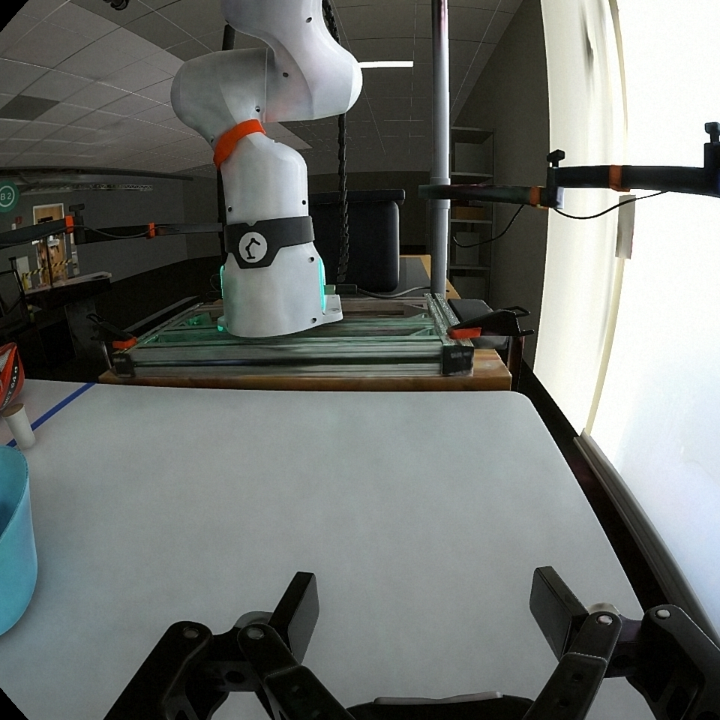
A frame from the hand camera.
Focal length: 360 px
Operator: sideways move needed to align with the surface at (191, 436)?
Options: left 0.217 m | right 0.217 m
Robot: left 0.217 m
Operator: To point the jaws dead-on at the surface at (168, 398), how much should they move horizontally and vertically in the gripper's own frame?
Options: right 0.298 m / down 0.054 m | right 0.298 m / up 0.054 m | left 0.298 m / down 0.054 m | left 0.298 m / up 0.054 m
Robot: left 0.298 m / up 0.054 m
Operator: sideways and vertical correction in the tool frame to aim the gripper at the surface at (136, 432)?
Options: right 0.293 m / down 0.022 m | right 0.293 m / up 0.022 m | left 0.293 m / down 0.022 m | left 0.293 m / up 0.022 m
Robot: left 0.293 m / up 0.022 m
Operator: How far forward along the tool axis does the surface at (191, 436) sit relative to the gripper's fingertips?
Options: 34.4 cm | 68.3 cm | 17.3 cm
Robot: 17.3 cm
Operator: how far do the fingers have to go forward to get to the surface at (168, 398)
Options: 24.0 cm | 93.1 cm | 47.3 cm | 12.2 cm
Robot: 24.0 cm
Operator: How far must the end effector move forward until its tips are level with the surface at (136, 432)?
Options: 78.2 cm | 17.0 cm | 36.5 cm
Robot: 17.0 cm
